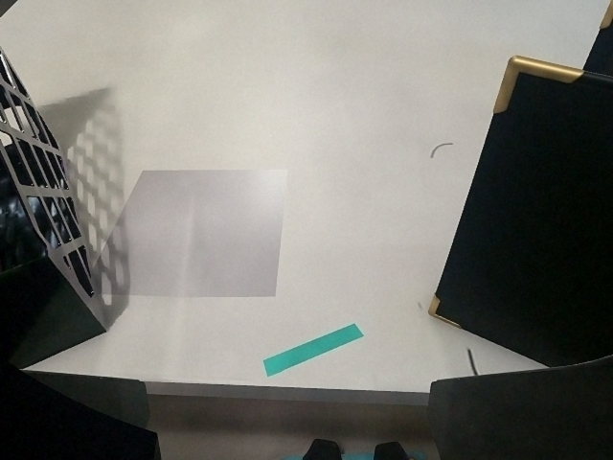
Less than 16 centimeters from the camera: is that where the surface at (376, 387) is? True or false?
False
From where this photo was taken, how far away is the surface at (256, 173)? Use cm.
45.4 centimeters
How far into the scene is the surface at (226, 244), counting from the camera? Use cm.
39.8 centimeters
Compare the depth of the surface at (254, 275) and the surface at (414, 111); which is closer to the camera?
The surface at (254, 275)
